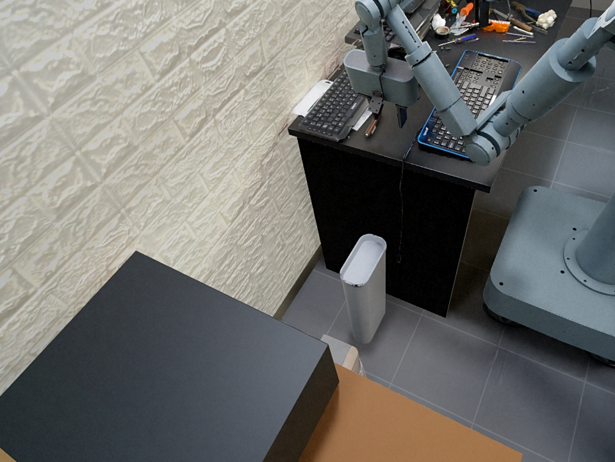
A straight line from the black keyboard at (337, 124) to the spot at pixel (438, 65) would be 0.45 meters long.
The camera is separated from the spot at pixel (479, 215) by 1.92 meters.
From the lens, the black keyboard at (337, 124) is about 1.19 meters away.
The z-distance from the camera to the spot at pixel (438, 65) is 0.77 meters.
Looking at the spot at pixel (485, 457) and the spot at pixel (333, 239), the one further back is the spot at pixel (333, 239).
